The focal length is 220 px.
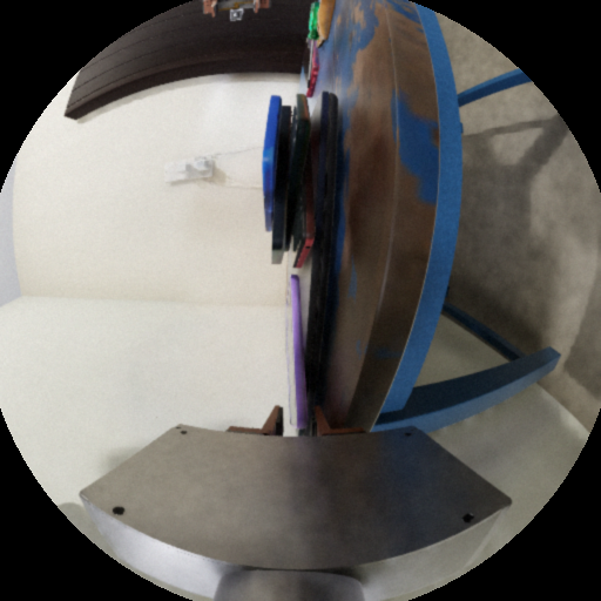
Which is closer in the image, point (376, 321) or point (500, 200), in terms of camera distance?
point (376, 321)

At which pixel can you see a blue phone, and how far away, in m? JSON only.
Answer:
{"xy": [268, 169], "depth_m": 0.120}

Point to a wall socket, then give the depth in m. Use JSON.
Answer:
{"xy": [169, 169], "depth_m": 0.667}

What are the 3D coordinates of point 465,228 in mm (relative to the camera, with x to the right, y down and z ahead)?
(730, -320, 746)

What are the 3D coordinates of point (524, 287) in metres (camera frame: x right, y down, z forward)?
(0.757, -0.046, 0.467)

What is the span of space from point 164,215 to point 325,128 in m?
0.88

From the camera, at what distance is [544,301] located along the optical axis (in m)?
0.38

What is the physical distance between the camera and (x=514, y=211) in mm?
469

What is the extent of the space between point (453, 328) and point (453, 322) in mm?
81

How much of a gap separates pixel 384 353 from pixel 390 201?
0.07 meters

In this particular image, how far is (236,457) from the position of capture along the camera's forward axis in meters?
0.08

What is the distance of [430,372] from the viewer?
50.3 centimetres

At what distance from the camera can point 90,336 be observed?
509mm

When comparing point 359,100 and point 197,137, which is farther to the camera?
point 197,137

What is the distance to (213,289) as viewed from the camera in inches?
35.03

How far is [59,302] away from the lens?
0.71m

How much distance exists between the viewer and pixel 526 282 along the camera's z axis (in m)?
0.46

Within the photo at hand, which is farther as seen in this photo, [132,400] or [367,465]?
[132,400]

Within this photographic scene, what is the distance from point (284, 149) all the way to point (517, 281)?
841mm
